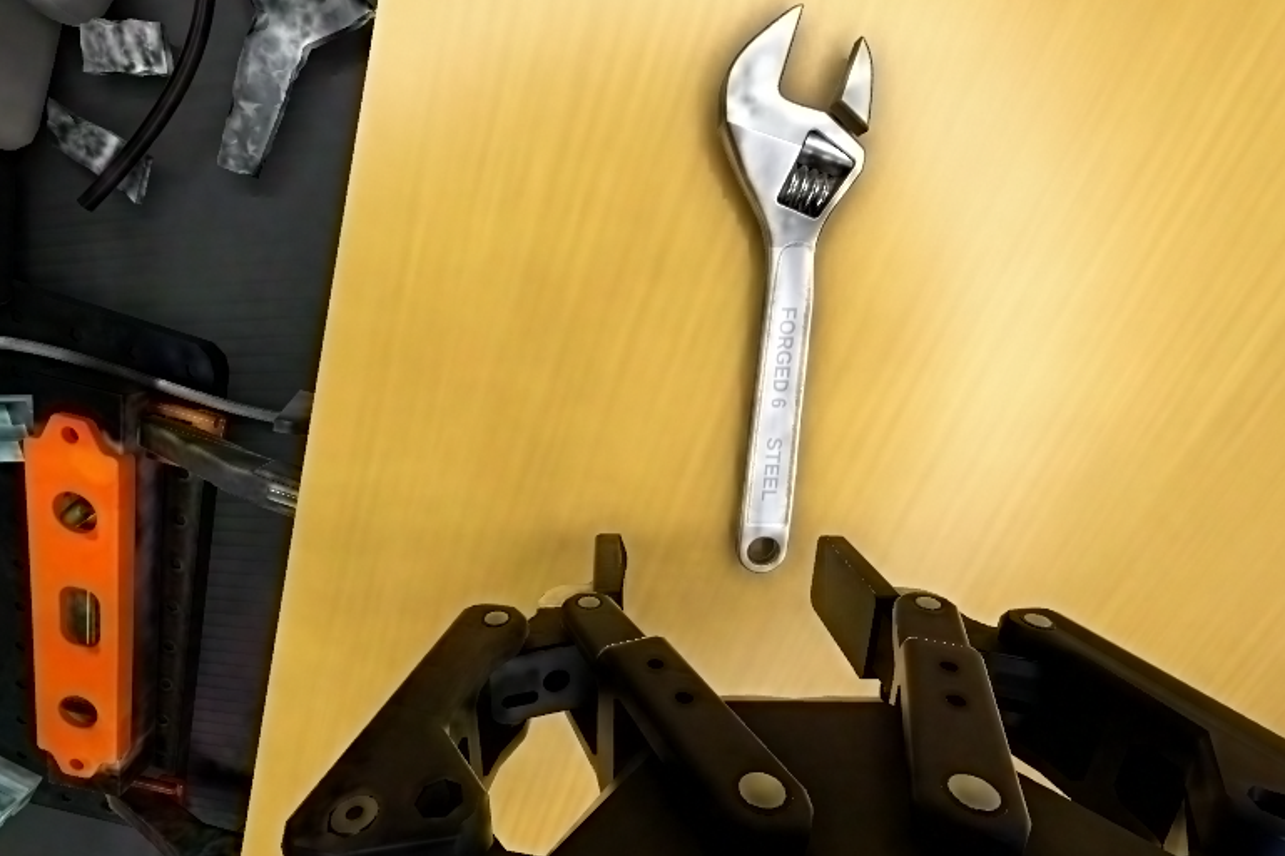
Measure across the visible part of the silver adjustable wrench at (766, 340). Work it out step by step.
Real size ≈ 12.7 cm
Edges: (741, 563), (794, 102)
Apparent size = √((794 - 741)² + (563 - 102)²) = 464 px
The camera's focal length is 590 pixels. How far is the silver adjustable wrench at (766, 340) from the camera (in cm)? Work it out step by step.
Distance from the camera = focal length × real size / apparent size = 590 × 12.7 / 464 = 16.1 cm
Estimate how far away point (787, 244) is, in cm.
15.9
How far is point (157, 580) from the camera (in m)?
0.301
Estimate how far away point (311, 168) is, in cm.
25.2
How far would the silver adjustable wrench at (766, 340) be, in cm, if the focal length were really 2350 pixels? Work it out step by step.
Distance from the camera = focal length × real size / apparent size = 2350 × 12.7 / 464 = 64.3 cm
